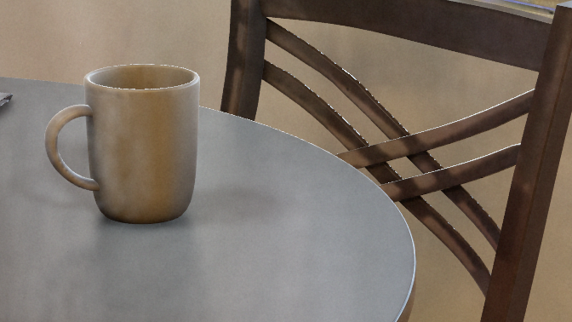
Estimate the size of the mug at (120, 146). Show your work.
Real size ≈ 12.6 cm
Edge pixels: (118, 221), (124, 64)
Apparent size = √((124 - 118)² + (221 - 64)²) = 157 px
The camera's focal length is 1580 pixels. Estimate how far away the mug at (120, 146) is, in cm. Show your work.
Depth = focal length · real size / apparent size = 1580 · 12.6 / 157 = 126.8 cm
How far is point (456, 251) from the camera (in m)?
1.517
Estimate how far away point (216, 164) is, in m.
1.363
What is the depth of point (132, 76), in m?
1.242
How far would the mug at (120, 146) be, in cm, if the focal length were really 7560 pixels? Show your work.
Depth = focal length · real size / apparent size = 7560 · 12.6 / 157 = 606.7 cm
